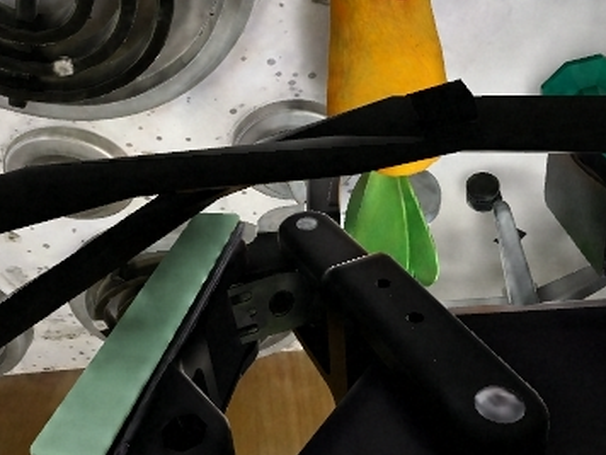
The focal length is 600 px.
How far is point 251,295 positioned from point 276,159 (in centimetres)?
7.4

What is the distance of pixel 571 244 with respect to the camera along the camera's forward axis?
1308 millimetres

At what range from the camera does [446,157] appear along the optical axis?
3.525ft

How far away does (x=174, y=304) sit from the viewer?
0.097m

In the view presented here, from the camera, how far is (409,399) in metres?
0.085

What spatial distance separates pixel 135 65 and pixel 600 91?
0.903 meters

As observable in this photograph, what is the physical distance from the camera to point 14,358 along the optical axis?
0.358 meters

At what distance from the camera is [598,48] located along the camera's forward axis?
2.946ft

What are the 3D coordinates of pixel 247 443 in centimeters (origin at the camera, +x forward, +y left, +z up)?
(35.9, 3.2, -12.3)

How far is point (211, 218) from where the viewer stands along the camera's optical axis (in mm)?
119

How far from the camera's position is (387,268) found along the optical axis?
0.323 feet

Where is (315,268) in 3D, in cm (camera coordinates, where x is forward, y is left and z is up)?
(10.8, -0.2, -0.7)
